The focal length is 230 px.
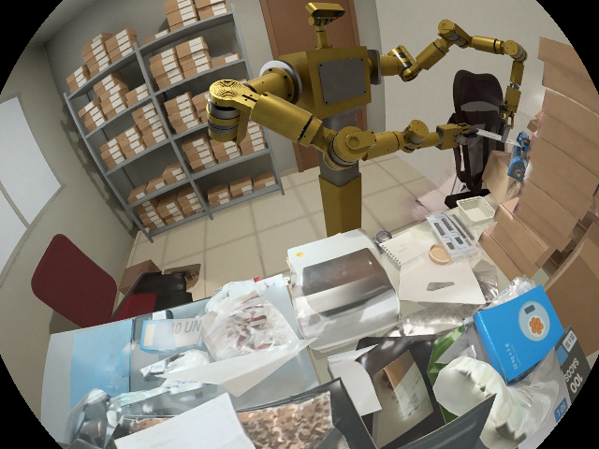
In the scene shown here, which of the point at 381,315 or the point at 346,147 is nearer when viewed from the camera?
the point at 381,315

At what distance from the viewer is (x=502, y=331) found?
0.240 meters

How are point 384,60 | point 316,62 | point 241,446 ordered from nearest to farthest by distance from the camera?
point 241,446 → point 316,62 → point 384,60

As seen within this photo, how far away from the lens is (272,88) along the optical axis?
56.6 cm

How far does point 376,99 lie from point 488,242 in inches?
90.33

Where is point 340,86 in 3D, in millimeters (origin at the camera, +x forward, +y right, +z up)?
(692, 146, 494)

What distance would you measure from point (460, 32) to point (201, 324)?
1.306 meters

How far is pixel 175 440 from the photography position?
188 mm

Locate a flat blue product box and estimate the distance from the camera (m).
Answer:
(520, 346), 0.203 m

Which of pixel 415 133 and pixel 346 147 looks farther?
pixel 415 133

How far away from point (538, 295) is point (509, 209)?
308mm

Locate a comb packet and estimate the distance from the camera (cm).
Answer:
(467, 245), 58.4 cm

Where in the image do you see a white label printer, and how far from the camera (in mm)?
(366, 303), 385 mm

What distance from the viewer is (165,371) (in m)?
0.425

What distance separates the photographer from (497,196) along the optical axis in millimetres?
725

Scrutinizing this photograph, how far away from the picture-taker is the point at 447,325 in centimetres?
40.1

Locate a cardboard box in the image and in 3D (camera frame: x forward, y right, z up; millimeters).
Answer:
[536,168], at (319, 585, 137)

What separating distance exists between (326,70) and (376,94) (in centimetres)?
203.5

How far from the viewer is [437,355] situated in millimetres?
287

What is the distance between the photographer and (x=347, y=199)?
105.6 cm

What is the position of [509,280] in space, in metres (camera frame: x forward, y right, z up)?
(0.480, 0.672, -0.178)
